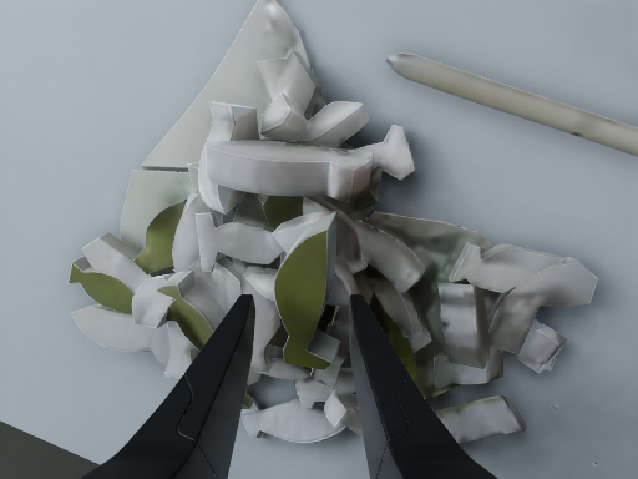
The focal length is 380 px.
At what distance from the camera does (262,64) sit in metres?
0.146

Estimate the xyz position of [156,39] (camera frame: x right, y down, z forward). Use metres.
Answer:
(-0.071, -0.087, 0.165)

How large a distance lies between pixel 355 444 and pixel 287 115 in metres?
0.171

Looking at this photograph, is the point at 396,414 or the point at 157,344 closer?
the point at 396,414

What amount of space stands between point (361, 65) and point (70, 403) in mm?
250

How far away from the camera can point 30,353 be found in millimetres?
224

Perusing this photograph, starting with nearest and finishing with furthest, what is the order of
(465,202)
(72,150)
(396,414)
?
1. (396,414)
2. (465,202)
3. (72,150)

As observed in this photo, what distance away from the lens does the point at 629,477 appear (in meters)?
0.182

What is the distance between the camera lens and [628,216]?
0.153 m

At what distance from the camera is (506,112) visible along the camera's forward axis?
0.146 metres

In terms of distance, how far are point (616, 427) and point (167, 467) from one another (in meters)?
0.201

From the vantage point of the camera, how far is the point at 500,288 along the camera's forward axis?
157mm

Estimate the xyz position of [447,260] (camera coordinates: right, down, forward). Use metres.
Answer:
(0.057, 0.009, 0.167)

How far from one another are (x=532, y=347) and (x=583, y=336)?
24mm

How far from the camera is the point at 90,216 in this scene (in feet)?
0.634

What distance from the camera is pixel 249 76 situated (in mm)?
160

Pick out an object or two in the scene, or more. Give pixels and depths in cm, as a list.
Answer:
- white foam offcut [261,160]: 12.7 cm

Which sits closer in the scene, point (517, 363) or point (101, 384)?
point (517, 363)
